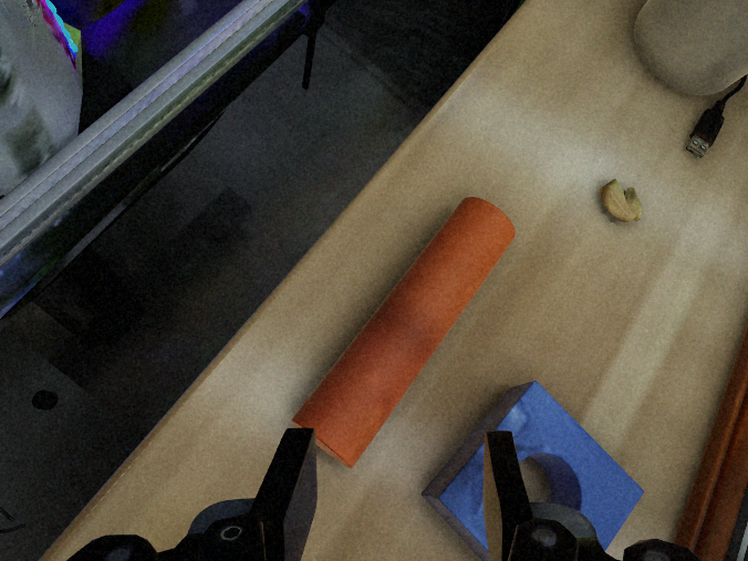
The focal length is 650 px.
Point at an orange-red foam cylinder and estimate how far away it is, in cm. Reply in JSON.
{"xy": [456, 257], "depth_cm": 33.8}
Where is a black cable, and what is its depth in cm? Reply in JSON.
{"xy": [706, 133], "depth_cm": 44.5}
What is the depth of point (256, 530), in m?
0.12
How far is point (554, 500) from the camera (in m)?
0.33
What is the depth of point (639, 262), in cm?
40.5
